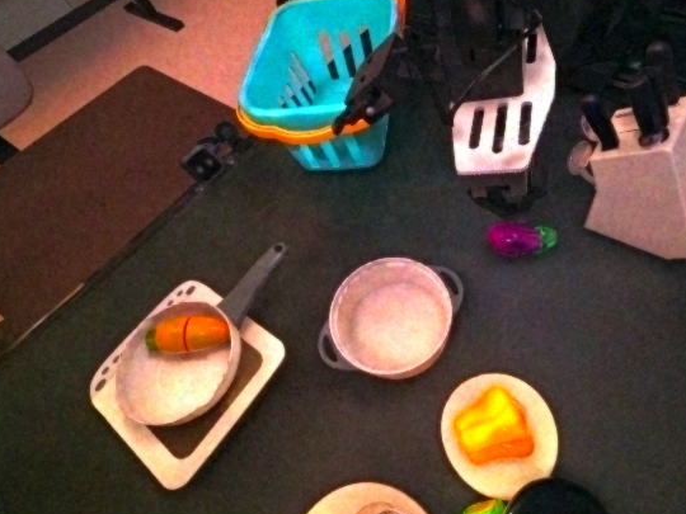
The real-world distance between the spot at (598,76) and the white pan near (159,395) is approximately 63 cm.
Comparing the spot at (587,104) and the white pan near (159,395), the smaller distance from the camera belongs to the spot at (587,104).
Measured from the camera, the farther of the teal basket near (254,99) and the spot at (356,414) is the teal basket near (254,99).
